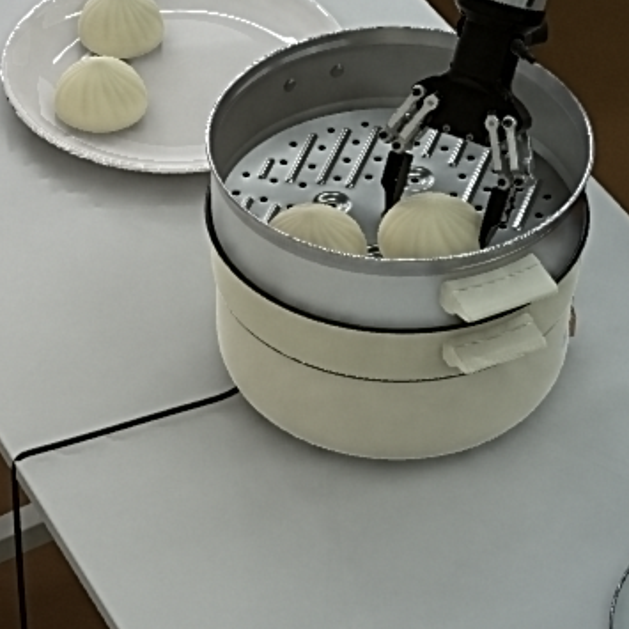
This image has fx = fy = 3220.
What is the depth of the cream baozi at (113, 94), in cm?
283.5
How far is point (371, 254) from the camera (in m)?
2.507
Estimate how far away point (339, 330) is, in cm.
243.0
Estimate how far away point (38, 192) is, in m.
2.797
